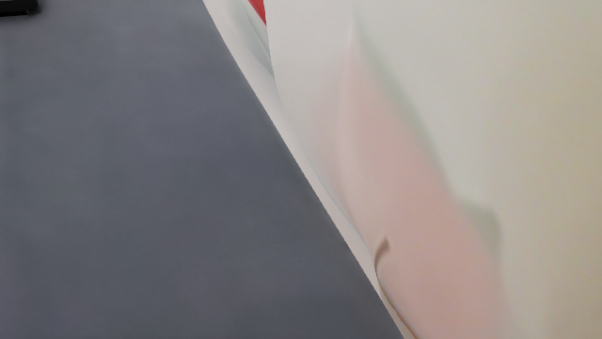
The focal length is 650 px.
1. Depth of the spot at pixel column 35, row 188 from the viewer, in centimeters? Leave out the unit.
38.8
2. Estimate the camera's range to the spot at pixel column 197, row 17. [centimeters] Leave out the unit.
56.5
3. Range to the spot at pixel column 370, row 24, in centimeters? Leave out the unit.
26.0
